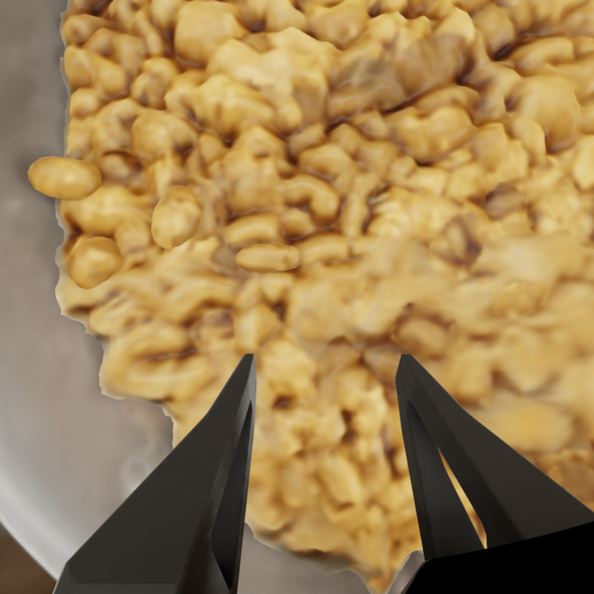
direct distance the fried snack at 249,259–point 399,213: 0.084 m
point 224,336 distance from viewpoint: 0.204 m
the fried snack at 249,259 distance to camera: 0.200 m
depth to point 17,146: 0.208 m
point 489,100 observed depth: 0.213 m
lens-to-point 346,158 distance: 0.208 m
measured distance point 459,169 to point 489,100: 0.045 m
